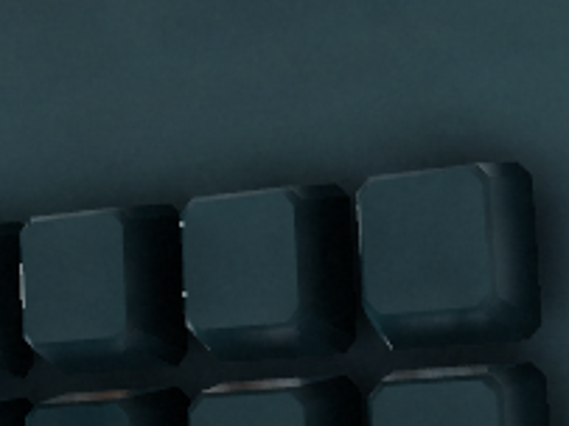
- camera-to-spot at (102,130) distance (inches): 6.6
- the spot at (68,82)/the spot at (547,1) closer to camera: spot at (547,1)
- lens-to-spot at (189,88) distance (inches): 6.5
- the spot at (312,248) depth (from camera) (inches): 5.9
